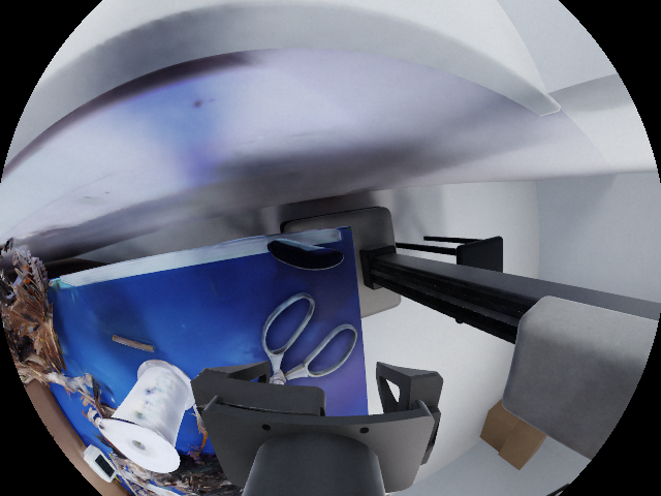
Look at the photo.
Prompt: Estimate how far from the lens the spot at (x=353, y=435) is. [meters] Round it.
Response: about 0.07 meters

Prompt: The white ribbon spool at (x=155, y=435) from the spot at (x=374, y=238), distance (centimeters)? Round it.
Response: about 93 centimeters

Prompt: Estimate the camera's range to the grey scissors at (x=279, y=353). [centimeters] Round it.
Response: about 26 centimeters

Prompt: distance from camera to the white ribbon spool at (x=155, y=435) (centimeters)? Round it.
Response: about 12 centimeters

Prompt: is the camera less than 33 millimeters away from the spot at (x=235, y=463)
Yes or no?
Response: no

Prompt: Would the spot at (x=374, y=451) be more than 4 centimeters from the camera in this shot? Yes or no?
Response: yes

